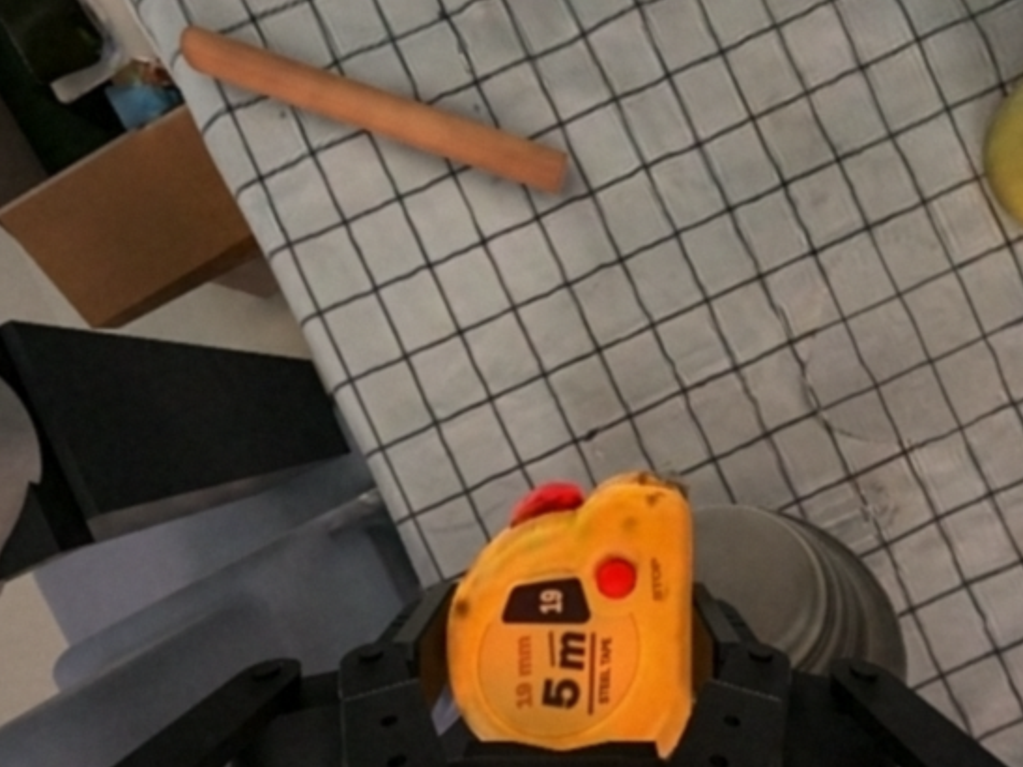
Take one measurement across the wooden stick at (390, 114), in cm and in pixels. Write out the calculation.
Actual span ~ 24.2 cm
Edges: (179, 42), (566, 175)
Span in pixels = sqrt((566 - 179)**2 + (175 - 42)**2) = 409 px
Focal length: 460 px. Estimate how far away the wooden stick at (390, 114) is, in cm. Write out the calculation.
Depth = focal length * actual span / span in pixels = 460 * 24.2 / 409 = 27.2 cm
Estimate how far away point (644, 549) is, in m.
0.119
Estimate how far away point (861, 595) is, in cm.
19.8
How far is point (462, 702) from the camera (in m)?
0.121
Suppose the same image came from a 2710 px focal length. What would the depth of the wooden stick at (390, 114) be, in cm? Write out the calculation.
Depth = focal length * actual span / span in pixels = 2710 * 24.2 / 409 = 160.3 cm
